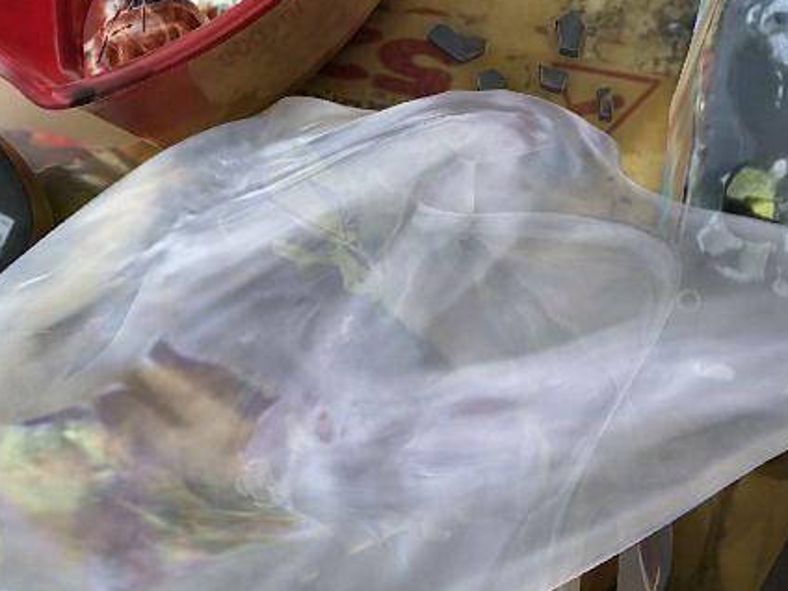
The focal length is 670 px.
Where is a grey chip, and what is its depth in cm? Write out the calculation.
Position in the image: (571, 36)
Edges: (563, 55), (573, 9)
Span in the image = √((573 - 563)² + (55 - 9)²) = 47 px
True span ≈ 2.1 cm
Distance from the camera = focal length · true span / span in the image = 670 · 2.1 / 47 = 29.9 cm
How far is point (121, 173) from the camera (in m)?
0.335
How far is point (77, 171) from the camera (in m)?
0.339
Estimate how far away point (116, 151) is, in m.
0.336
